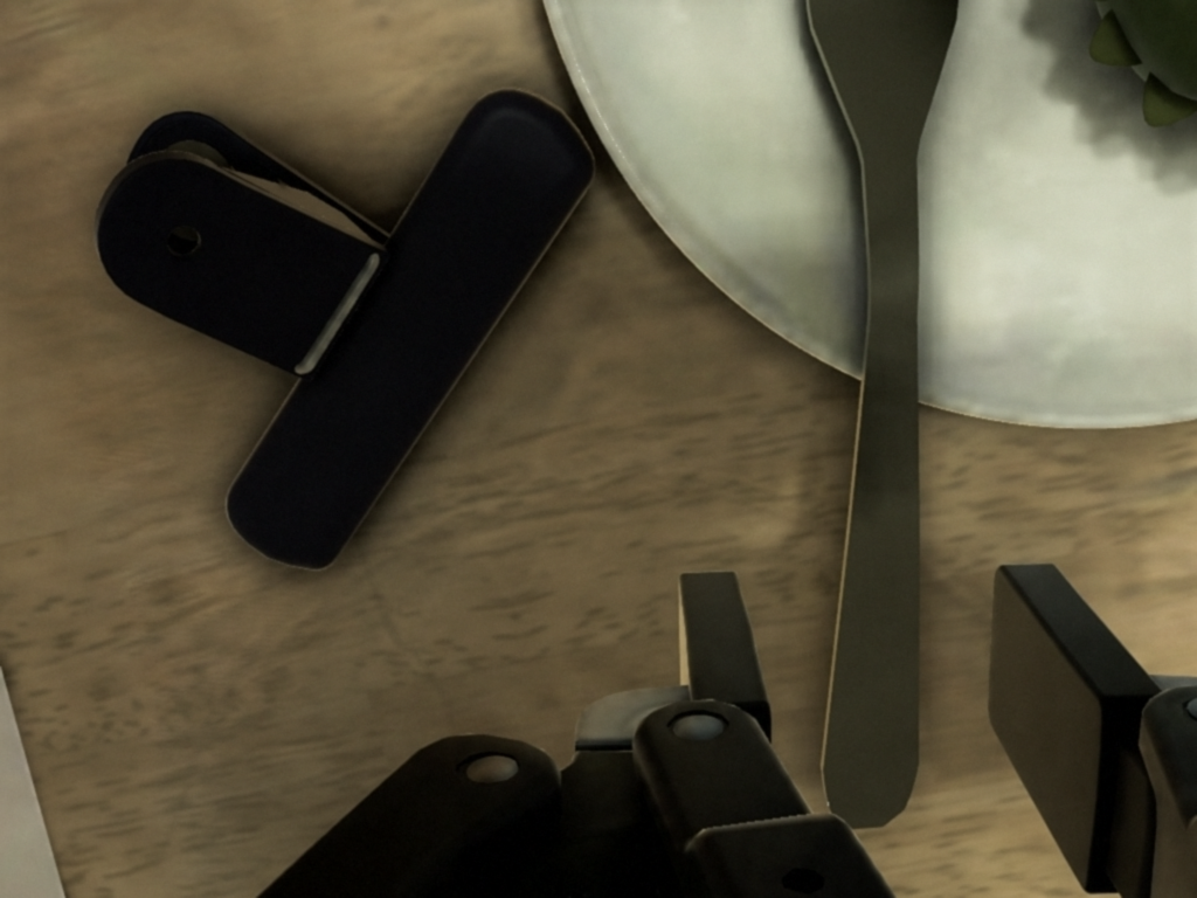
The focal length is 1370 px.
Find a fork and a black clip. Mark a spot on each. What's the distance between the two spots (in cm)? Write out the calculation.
Fork: pixel (879, 78), depth ≈ 20.1 cm
Black clip: pixel (470, 253), depth ≈ 21.3 cm
Difference in the image plane ≈ 6.5 cm
Depth difference = 21.3 - 20.1 = 1.2 cm
Distance = √(difference in the image plane² + depth difference²) = √(6.5² + 1.2²) = 6.6 cm
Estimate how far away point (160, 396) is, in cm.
23.3
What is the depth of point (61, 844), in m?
0.259
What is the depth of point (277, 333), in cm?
20.9
